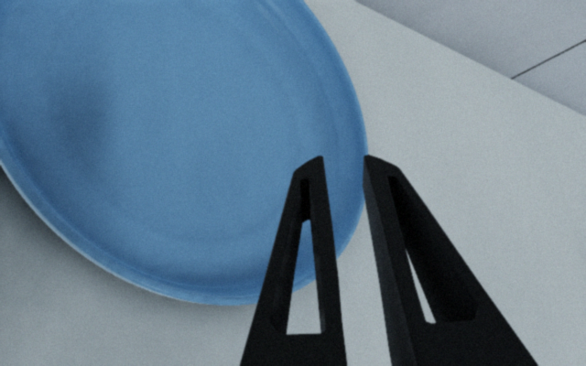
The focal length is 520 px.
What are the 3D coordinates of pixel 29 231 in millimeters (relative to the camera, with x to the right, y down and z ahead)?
(-97, 18, 191)

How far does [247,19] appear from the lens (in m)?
0.297

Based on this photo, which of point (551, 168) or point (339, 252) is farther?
point (551, 168)

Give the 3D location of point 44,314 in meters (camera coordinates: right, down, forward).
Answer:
(-0.089, 0.047, 0.185)

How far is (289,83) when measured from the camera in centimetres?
30.2

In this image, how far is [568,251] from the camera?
0.483 meters

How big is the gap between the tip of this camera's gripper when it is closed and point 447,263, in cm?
4.0

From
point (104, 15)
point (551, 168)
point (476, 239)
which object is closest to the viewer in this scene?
point (104, 15)

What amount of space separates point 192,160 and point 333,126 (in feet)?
0.313

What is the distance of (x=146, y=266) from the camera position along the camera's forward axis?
205 mm

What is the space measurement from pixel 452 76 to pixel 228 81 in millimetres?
253

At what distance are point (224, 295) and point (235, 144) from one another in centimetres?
8.4

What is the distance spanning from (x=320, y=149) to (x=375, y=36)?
0.467 ft

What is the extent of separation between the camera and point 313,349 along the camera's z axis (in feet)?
0.245

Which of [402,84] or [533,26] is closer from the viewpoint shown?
[402,84]

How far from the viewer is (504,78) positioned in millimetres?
528

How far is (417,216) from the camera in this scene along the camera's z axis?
4.08 inches

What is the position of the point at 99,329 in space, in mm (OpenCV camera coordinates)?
(-73, 55, 195)

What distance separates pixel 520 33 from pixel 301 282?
363 mm

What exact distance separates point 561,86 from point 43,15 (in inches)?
21.39

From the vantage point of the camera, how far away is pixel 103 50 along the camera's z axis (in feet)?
0.762

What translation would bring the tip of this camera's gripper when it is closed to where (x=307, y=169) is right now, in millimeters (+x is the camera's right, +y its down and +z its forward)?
(-10, -2, -8)

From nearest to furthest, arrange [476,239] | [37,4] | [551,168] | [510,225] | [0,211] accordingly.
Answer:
[0,211], [37,4], [476,239], [510,225], [551,168]

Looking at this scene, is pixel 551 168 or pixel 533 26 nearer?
pixel 533 26

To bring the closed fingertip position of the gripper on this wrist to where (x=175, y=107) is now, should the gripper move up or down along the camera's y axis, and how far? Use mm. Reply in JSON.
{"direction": "up", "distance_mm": 35}

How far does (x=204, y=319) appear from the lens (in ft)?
0.735

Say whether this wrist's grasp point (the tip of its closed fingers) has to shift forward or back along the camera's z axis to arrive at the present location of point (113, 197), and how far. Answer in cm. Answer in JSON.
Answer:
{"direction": "forward", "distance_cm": 8.7}
